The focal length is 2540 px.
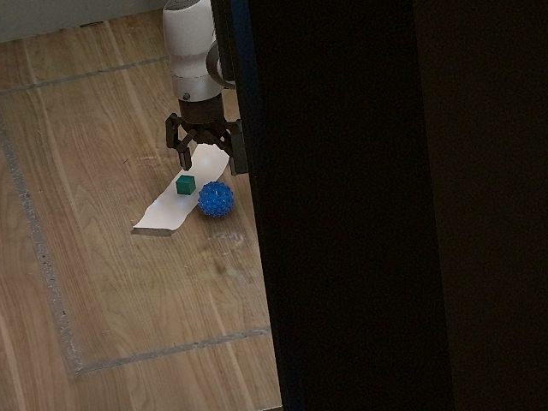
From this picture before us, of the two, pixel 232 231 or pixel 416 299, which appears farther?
pixel 232 231

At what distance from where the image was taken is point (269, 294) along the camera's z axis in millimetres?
2449

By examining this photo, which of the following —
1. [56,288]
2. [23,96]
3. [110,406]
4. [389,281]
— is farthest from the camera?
[23,96]

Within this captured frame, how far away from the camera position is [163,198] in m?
4.54

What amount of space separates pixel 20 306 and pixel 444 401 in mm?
1852

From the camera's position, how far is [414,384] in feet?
8.25

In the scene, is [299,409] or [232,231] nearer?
[299,409]

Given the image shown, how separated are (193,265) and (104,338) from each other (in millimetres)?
244

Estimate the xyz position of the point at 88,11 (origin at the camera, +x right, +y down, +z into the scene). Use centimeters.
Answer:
(-37.9, -39.6, 519.5)

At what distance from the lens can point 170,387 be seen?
4.02 metres

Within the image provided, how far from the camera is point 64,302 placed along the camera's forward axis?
4.28 metres

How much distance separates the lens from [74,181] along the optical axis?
4.64 m

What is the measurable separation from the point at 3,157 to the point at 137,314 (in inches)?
25.83

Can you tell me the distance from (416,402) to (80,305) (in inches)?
70.94

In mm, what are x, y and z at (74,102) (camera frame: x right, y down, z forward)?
(-386, -199, 4909)

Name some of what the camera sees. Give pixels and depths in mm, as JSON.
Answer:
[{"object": "blue spiky ball", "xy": [215, 205], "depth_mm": 4425}]

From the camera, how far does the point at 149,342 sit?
4.14 meters

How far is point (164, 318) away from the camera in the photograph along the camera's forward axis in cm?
419.8
